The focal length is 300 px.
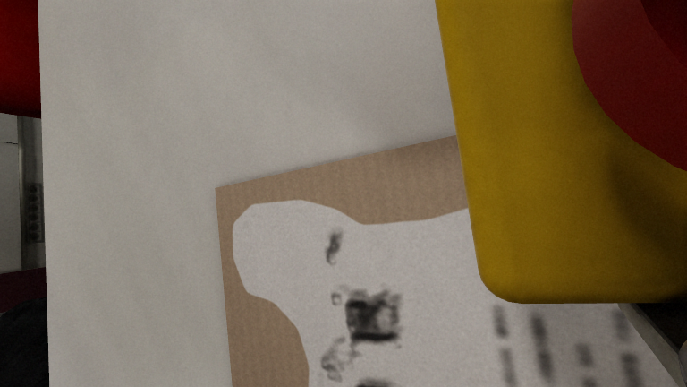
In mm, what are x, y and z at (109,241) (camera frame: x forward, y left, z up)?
(253, 199, -41)

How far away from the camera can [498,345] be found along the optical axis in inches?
5.46

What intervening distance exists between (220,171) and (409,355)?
16.6 cm

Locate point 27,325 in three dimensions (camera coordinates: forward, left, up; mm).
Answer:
(353, 375, -157)

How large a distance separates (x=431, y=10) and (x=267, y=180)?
13.5 centimetres

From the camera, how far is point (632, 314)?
0.052 metres

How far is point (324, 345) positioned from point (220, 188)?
12.2 centimetres

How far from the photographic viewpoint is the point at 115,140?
25.5 centimetres

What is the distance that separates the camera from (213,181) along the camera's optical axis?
212 mm

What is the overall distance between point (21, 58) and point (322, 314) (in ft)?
1.734

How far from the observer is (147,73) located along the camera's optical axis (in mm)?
243

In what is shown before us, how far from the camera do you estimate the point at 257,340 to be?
0.189 metres

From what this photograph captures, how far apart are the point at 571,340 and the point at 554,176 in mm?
122

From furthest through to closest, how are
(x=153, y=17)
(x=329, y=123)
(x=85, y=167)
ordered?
(x=85, y=167)
(x=153, y=17)
(x=329, y=123)

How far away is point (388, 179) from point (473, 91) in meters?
0.107

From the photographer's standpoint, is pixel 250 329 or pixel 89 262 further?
pixel 89 262

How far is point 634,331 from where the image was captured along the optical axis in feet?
0.397

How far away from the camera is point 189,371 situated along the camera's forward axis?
0.703 feet

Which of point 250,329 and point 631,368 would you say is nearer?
point 631,368

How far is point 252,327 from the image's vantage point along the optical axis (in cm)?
19.1

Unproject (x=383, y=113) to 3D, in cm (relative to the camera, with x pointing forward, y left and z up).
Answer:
(16.7, -2.2, 4.5)

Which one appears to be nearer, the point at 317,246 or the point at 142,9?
the point at 317,246

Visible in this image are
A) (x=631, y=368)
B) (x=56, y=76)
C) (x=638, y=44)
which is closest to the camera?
(x=638, y=44)
